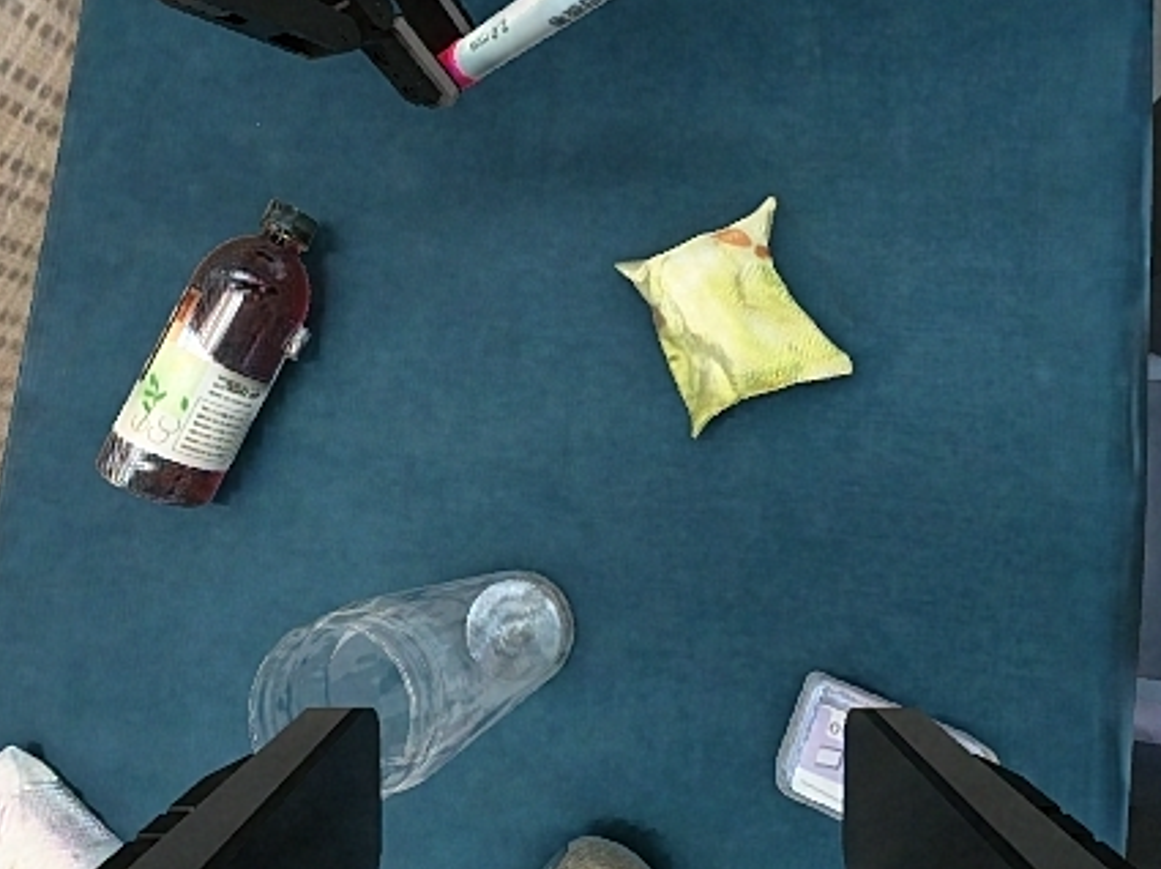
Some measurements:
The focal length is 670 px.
<question>Straight-line distance, the dark brown drink bottle @ (247, 296) to the yellow green snack bag @ (717, 345)? Give it in cm. No need to be exact. Leave out the unit.</question>
<answer>27</answer>
<question>How long is the dark brown drink bottle @ (247, 296) please? Give it in cm. No need to be exact. Leave out the unit.</question>
<answer>18</answer>
